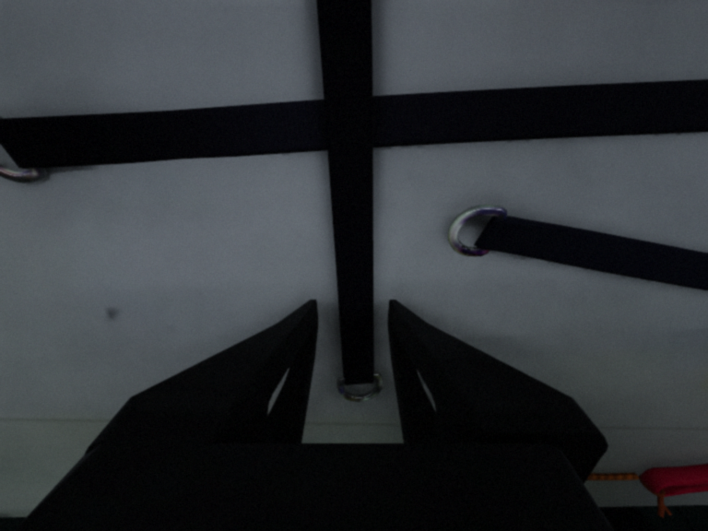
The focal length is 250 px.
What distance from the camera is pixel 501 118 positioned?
92mm

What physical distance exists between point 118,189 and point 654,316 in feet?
0.825

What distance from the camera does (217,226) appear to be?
0.108 m

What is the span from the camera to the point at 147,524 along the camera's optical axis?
0.100ft

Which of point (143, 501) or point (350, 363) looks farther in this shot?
point (350, 363)

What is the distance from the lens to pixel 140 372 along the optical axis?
13.8 centimetres

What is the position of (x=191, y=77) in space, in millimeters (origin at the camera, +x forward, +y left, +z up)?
(88, 57, 65)

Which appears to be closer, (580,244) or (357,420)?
(580,244)

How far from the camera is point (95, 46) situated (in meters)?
0.085

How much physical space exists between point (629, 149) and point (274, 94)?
0.443 ft

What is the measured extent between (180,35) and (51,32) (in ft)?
0.138

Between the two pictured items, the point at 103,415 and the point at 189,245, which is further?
the point at 103,415

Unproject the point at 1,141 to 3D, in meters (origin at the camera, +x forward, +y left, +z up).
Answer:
(0.090, 0.125, 0.044)

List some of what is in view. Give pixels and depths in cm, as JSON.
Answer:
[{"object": "black strap", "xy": [543, 237], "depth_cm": 10.5}]

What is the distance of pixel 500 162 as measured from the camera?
3.90 inches

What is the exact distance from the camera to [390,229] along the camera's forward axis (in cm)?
10.9

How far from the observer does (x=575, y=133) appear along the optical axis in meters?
0.094

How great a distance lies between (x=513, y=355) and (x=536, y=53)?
5.16 inches
